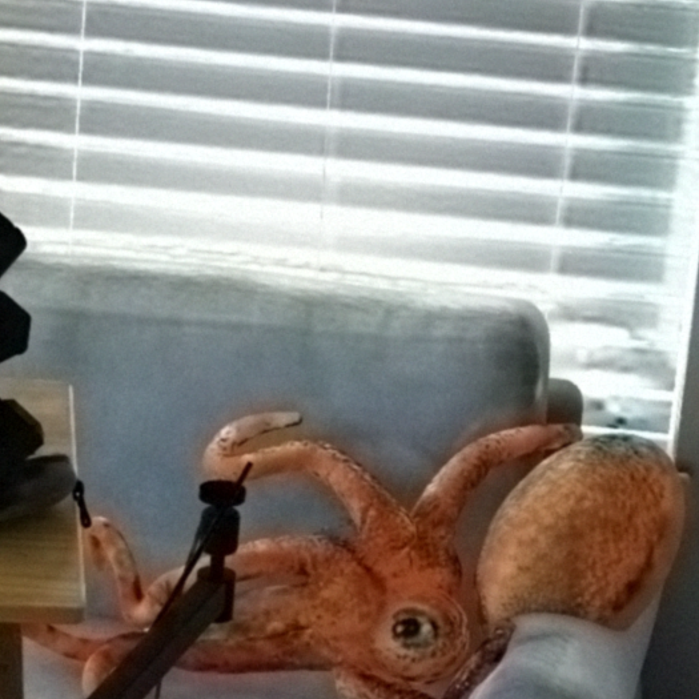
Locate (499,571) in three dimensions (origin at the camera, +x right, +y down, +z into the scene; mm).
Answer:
(155, 230, 3881)

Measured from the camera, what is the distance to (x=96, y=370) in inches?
162.15

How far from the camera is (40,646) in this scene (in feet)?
13.287

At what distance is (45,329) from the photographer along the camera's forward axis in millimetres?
4120

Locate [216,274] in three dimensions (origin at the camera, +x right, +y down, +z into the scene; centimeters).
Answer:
(-14.8, -8.3, 417.3)

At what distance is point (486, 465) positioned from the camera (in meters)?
3.959

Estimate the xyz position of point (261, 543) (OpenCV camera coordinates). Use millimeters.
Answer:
(-91, 200, 3871)

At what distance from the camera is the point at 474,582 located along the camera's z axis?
12.870 feet

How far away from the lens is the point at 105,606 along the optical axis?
4.150m

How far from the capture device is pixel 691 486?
4326mm

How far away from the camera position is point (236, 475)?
3975 mm

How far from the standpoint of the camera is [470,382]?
4.064 meters
